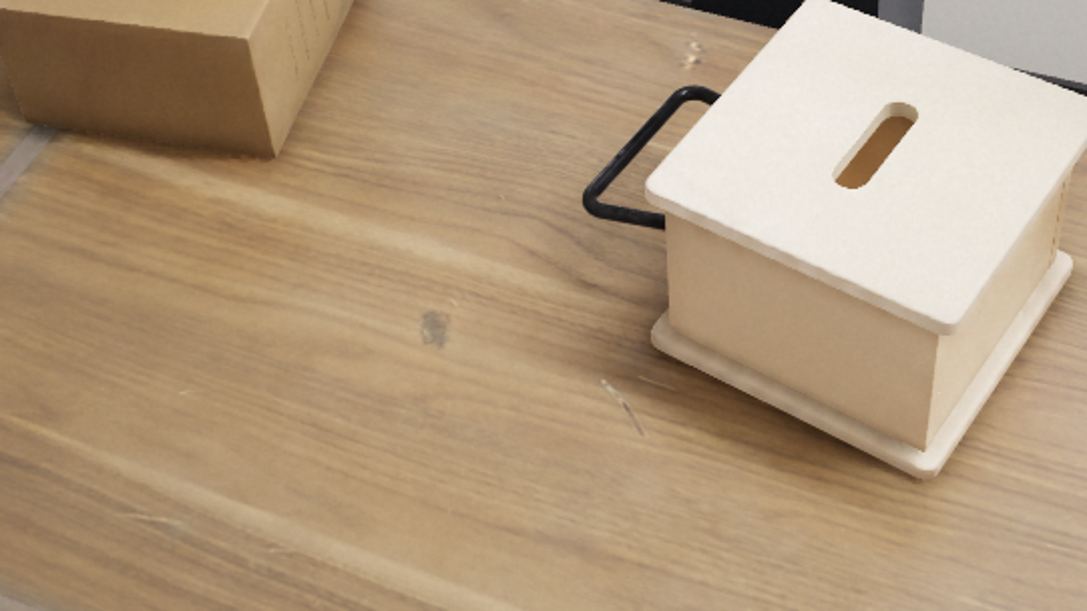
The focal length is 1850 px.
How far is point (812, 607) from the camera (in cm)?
78.1
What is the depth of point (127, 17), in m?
0.954
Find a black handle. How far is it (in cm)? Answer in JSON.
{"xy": [625, 212], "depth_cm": 87.4}
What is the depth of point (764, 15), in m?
1.344
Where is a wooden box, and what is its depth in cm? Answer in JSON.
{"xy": [959, 274], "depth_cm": 75.5}
